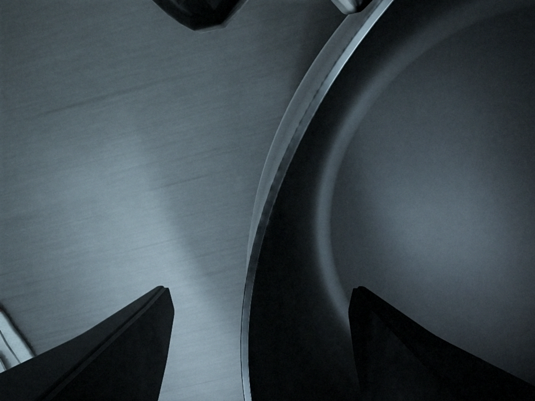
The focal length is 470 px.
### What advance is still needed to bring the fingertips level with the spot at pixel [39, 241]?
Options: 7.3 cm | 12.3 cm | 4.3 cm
7.3 cm

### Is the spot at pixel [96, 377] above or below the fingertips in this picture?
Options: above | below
below

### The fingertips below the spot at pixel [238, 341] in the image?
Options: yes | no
no

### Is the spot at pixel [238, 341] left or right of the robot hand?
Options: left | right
left

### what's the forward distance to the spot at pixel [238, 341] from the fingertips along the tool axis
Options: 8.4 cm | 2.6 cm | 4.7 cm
4.7 cm

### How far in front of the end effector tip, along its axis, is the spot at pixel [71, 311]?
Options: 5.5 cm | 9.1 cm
5.5 cm

